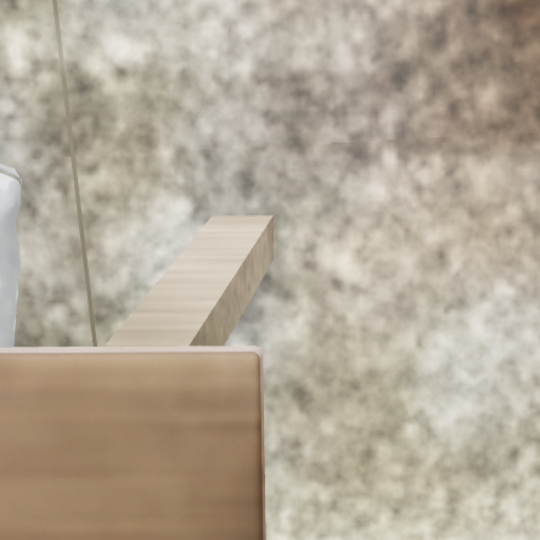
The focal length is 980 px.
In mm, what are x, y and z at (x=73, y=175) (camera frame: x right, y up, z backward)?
(-108, 50, -559)

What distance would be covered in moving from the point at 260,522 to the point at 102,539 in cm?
5.7

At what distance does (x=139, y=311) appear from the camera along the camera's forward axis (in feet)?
1.410

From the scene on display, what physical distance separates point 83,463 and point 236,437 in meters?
0.056

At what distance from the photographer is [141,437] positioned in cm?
34.6

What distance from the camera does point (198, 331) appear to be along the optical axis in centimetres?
41.0

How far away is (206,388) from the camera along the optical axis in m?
0.344

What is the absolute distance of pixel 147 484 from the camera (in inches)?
13.65

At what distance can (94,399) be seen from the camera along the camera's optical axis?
1.137ft

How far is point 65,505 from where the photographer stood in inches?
13.73

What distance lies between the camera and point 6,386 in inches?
13.70

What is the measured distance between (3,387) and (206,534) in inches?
3.49

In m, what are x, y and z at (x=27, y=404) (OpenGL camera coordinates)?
(-0.085, -0.048, -0.348)

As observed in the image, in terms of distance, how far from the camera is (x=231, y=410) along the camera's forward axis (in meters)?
0.344

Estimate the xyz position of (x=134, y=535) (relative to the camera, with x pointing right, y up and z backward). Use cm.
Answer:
(-4.9, -9.6, -34.8)
